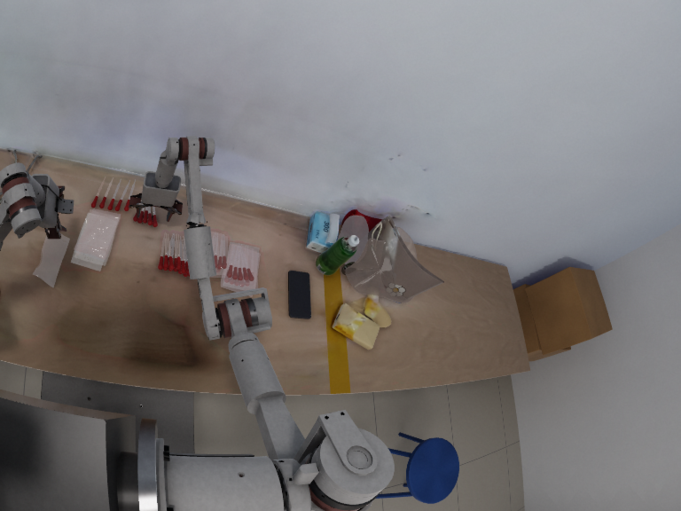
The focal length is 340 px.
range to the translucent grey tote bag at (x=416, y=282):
104.4 cm.
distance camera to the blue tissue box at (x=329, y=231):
107.7 cm.
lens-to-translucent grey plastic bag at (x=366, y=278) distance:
106.2 cm.
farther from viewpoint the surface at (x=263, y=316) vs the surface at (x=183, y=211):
The surface at (x=183, y=211).
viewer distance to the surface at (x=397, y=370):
105.4 cm.
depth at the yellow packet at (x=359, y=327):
101.6 cm.
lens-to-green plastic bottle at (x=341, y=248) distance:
96.0 cm.
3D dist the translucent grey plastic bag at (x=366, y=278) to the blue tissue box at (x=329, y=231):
18.9 cm.
